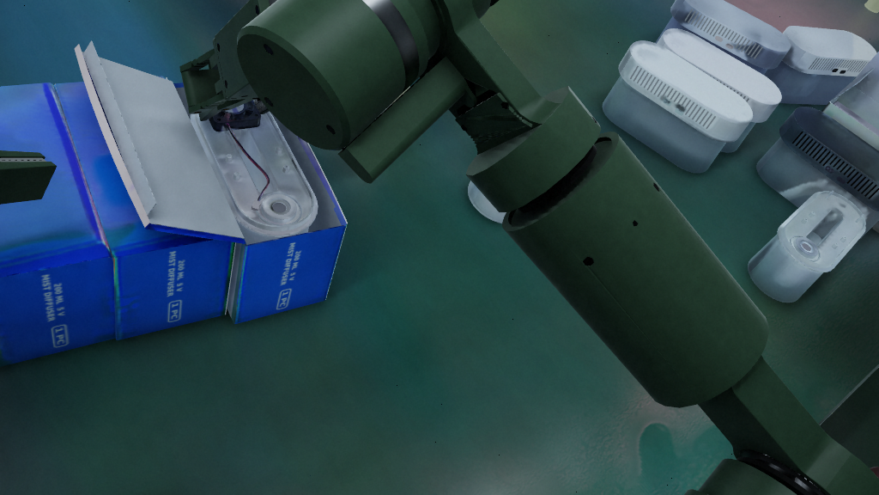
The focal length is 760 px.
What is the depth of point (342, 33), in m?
0.26
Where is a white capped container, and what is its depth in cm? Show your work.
Location: (668, 125)
Endpoints: (607, 94), (712, 161)
Apparent size = sqrt((712 - 607)**2 + (161 - 94)**2) = 125 px
True size ~ 15.1 cm
Depth = focal length * true size / apparent size = 760 * 15.1 / 125 = 91.8 cm
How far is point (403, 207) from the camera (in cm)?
75.4
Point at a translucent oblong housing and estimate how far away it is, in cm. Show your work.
Location: (779, 279)
Endpoints: (782, 222), (830, 270)
Apparent size = sqrt((830 - 782)**2 + (270 - 222)**2) = 68 px
True size ~ 6.9 cm
Depth = focal length * true size / apparent size = 760 * 6.9 / 68 = 77.1 cm
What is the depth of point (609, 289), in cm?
31.1
